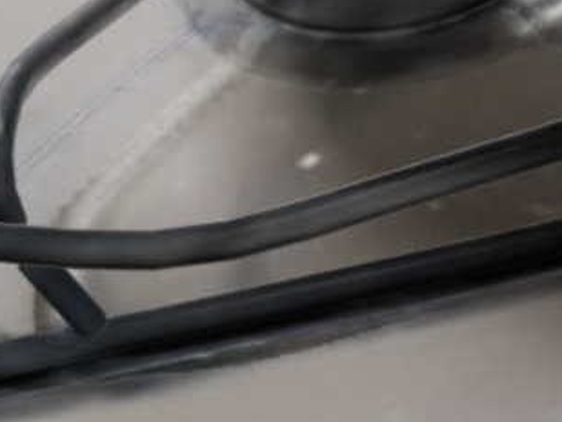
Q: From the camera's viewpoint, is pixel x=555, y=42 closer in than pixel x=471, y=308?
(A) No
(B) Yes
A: A
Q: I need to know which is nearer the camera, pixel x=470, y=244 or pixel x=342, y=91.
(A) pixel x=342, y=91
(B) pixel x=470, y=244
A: B
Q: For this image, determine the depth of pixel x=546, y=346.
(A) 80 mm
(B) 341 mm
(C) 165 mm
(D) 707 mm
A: C
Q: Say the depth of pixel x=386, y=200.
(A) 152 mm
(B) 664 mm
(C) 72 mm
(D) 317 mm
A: A
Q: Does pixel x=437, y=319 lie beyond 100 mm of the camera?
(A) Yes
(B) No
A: A
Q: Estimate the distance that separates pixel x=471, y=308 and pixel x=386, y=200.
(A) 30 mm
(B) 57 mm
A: A
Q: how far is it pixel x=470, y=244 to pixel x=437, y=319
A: 16 mm
